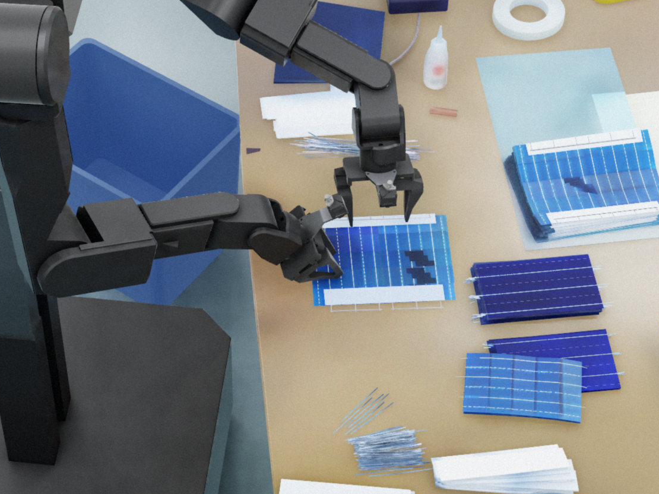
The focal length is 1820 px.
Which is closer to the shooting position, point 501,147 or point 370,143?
point 370,143

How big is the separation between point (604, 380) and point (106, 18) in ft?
6.49

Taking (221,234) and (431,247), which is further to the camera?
(431,247)

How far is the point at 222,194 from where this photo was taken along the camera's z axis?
2602 millimetres

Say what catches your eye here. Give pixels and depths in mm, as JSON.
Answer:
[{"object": "blue solar cell panel", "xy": [405, 254], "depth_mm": 2787}, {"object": "translucent blue sheet", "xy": [599, 104], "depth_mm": 3011}, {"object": "stacked solar panels", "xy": [553, 191], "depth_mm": 2857}]

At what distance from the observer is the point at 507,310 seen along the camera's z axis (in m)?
2.70

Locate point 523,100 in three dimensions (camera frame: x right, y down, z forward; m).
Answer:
(0.322, -0.244, 3.014)

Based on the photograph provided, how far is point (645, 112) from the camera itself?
118.20 inches

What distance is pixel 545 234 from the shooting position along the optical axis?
2795 mm

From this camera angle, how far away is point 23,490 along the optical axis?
3.10 meters

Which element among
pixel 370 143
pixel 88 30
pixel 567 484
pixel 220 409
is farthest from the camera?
pixel 88 30

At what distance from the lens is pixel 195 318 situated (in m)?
3.35

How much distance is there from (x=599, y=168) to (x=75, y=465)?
102.8 centimetres

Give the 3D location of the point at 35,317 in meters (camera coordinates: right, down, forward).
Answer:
(-0.463, 0.112, 2.867)

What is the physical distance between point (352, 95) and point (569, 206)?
1.377 ft

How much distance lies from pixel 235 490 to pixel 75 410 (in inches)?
14.50

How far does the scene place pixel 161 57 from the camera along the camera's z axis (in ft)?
13.60

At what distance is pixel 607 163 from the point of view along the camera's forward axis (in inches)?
113.85
